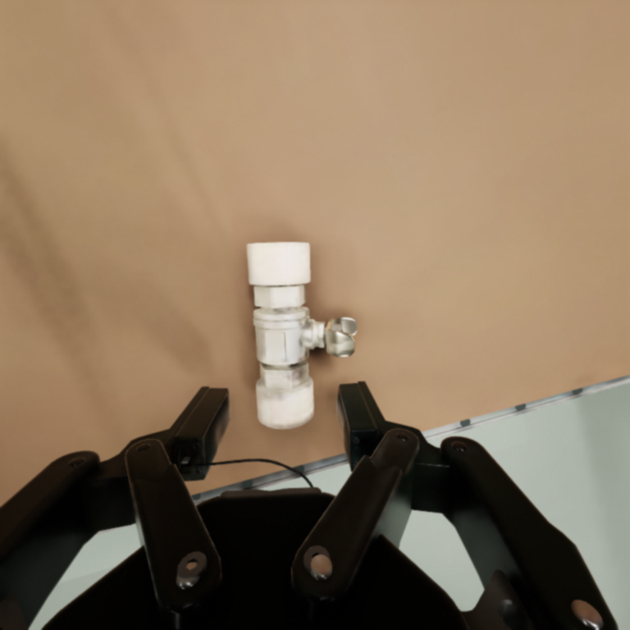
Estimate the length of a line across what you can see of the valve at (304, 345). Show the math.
Physical span ≈ 9.9 cm
Edges: (298, 242), (310, 419)
Apparent span = √((310 − 298)² + (419 − 242)²) = 177 px
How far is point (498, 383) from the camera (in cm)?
19.7
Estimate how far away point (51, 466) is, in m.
0.10
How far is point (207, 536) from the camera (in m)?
0.07
